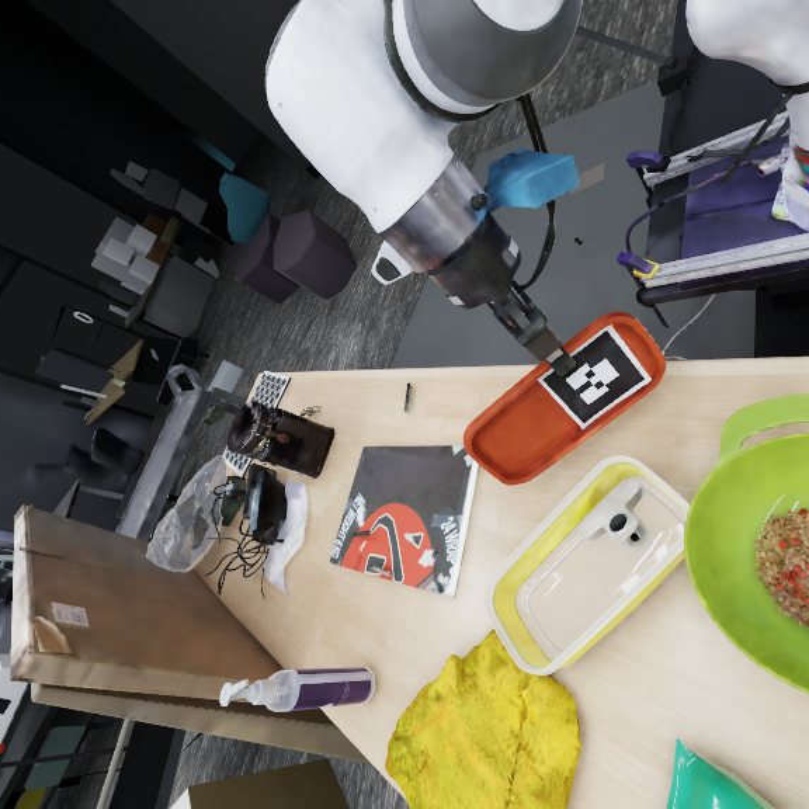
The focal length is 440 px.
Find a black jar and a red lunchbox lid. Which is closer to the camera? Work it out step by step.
Black jar: at (301, 455), depth ~ 91.0 cm
Red lunchbox lid: at (523, 440), depth ~ 52.1 cm
Depths: 52.1 < 91.0
Closer: red lunchbox lid
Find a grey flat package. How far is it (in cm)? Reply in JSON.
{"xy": [422, 506], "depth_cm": 70.4}
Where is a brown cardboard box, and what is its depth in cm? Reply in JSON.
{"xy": [76, 586], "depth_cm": 73.5}
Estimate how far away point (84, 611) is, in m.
0.661
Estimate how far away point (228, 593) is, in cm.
100.3
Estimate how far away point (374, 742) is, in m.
0.599
